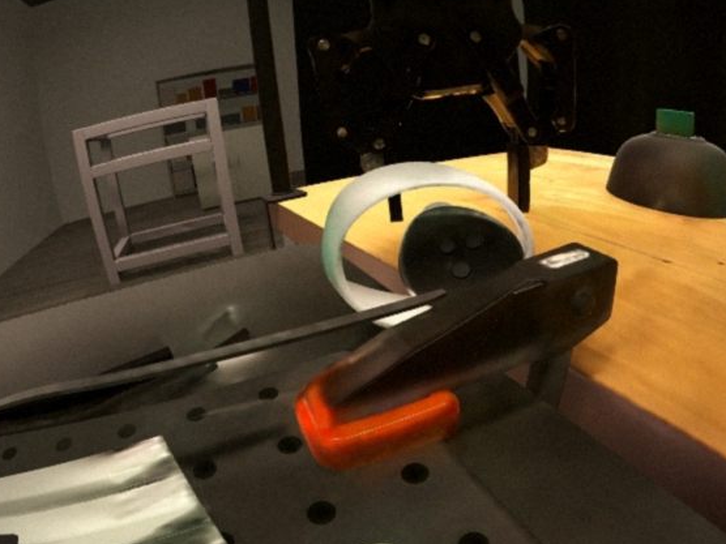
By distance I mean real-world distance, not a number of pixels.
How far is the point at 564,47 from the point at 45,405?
29.6cm

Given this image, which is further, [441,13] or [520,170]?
[520,170]

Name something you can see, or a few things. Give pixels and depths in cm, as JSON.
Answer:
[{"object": "dark bowl", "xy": [660, 168], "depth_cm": 28.8}, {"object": "green block", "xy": [686, 120], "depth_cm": 28.1}]

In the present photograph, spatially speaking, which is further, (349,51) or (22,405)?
(349,51)

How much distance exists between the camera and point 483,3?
15.9cm

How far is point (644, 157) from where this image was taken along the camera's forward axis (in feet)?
1.000

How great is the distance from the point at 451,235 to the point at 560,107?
9.4cm

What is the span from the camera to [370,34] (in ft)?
0.561

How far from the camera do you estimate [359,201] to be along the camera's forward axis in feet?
0.573

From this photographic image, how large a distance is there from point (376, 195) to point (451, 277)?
0.161 feet

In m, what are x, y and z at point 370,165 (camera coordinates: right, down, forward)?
(0.004, -0.055, 0.199)

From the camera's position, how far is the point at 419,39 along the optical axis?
164mm

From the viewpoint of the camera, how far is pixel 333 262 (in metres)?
0.172

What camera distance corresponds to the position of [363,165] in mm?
199

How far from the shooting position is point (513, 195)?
0.206 meters

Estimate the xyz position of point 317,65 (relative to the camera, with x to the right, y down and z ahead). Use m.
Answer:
(-0.021, -0.102, 0.174)

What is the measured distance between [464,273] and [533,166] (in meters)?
0.080
